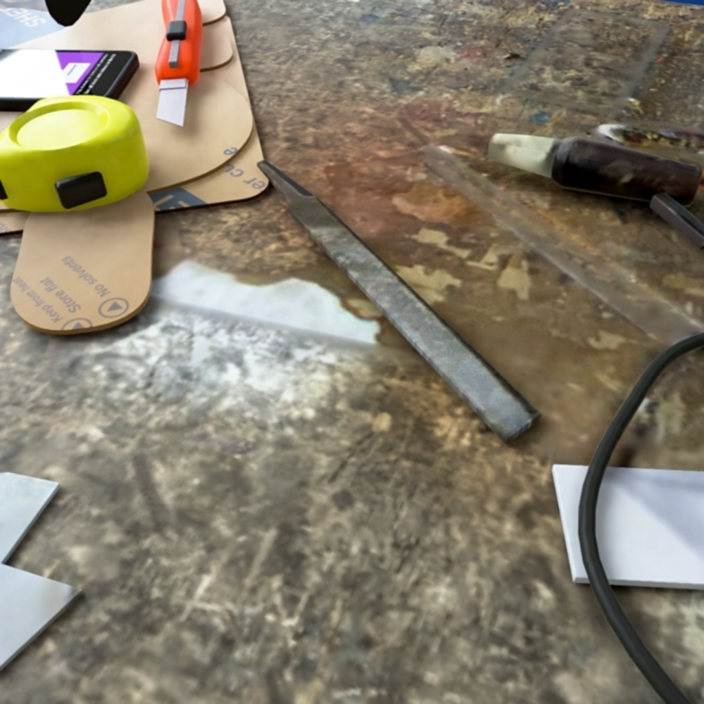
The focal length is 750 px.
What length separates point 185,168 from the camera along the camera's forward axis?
45.9cm

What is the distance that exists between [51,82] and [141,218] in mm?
178

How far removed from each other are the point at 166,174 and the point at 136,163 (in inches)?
1.10

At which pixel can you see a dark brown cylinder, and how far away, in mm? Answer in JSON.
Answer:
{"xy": [669, 188], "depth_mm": 410}

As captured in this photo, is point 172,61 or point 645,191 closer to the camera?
point 645,191

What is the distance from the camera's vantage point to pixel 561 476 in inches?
11.60

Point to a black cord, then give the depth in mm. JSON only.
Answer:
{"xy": [590, 554], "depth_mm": 264}

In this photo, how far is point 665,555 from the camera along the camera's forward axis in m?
0.27

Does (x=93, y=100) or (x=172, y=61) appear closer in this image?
(x=93, y=100)

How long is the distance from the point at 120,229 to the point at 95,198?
0.02 metres

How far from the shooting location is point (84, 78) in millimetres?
527

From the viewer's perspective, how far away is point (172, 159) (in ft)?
1.53

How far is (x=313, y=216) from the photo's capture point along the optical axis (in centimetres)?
41.9

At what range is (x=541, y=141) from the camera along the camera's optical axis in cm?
43.4

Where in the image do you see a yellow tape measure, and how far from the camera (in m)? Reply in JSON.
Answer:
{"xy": [84, 144], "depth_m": 0.405}

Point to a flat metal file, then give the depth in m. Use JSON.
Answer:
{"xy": [397, 295], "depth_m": 0.371}

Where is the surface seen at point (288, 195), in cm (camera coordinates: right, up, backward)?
(-3.7, 9.1, -43.4)

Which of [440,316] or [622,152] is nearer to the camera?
[440,316]

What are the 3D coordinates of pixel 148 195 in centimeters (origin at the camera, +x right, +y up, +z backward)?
(-12.0, 9.2, -43.9)

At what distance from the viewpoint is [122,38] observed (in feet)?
1.97

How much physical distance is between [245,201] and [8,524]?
0.23 meters

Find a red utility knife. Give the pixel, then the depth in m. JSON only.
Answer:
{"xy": [177, 38], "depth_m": 0.541}
